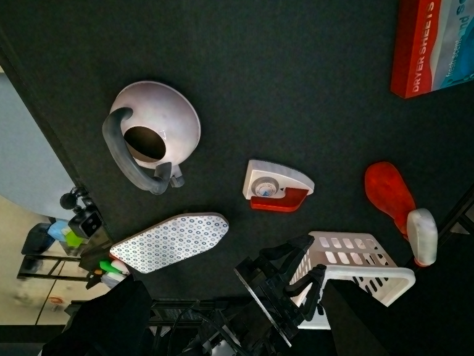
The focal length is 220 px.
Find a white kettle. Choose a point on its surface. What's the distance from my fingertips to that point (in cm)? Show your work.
Where the fingertips would meet: at (238, 284), depth: about 8.6 cm
White kettle: at (133, 120), depth: about 25.8 cm
Forward = object depth - fingertip depth = 25.8 - 8.6 = 17.2 cm
Right of the fingertips: about -12.3 cm
Down from the fingertips: about -10.9 cm
Straight-line distance = sqrt(forward^2 + right^2 + down^2) = sqrt(17.2^2 + (-12.3)^2 + (-10.9)^2) = 23.8 cm
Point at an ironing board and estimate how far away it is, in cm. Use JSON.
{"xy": [149, 257], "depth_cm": 49.2}
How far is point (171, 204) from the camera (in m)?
0.439
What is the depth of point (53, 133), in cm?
34.4
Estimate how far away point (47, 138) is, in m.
0.350
